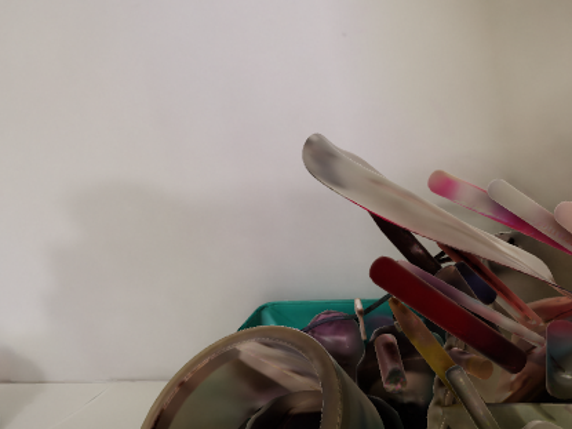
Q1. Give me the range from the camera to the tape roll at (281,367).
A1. 11.6 inches

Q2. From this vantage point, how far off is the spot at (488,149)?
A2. 12.8 inches

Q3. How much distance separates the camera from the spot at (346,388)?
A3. 9.7 inches

